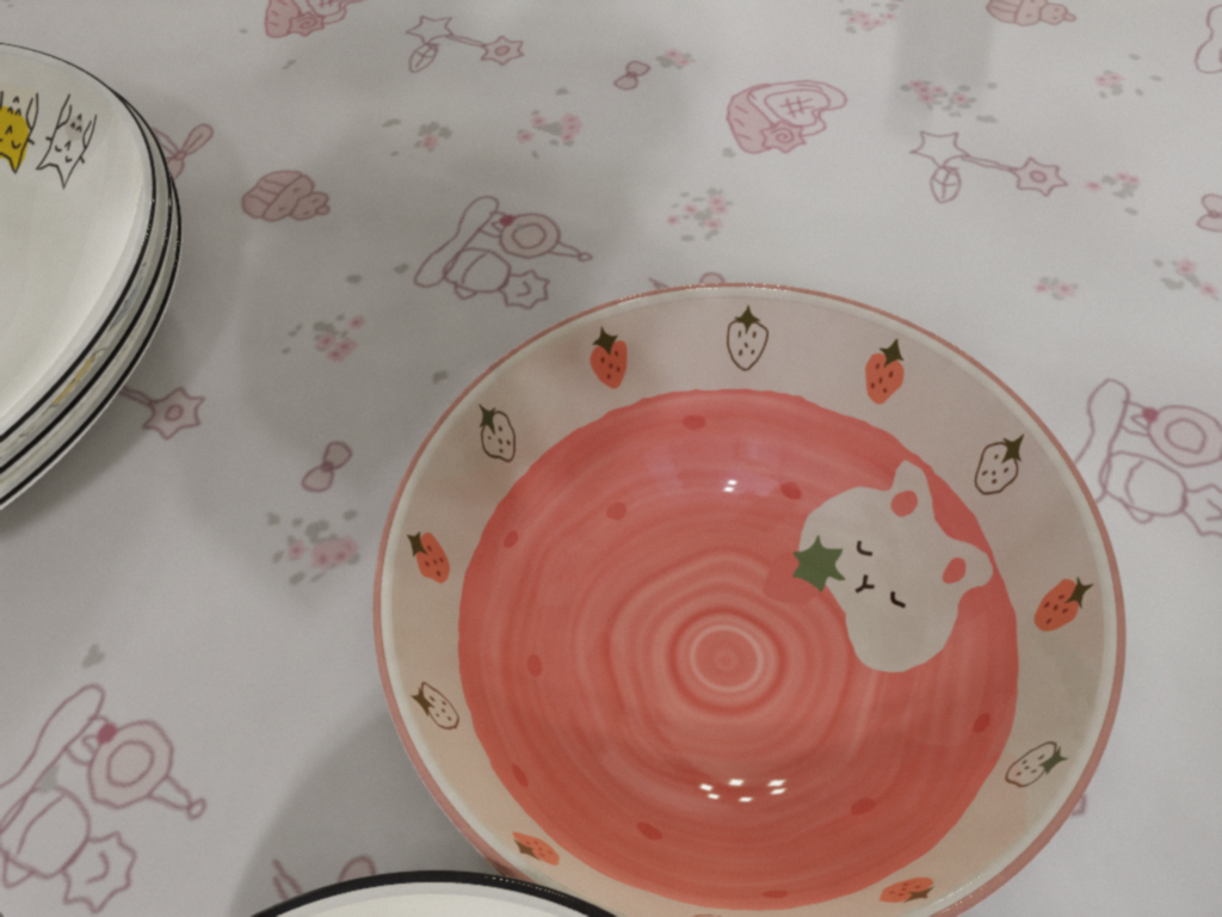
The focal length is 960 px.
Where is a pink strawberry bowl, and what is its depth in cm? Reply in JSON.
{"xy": [573, 548], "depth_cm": 21.3}
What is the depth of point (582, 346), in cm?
19.7
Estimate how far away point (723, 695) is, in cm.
20.2
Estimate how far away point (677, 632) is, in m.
0.210
